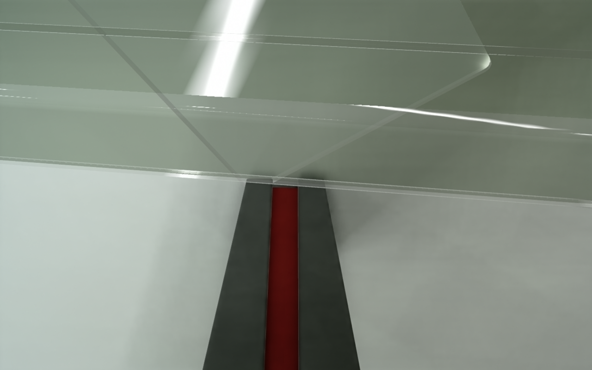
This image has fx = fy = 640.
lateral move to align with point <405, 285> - 2.5 cm to the right
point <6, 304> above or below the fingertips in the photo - Below
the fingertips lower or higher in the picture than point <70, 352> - Higher
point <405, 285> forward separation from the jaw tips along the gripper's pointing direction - 0.5 cm
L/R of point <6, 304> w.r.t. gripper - Left
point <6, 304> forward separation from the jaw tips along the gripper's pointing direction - 0.5 cm
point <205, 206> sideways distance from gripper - 1.6 cm to the left
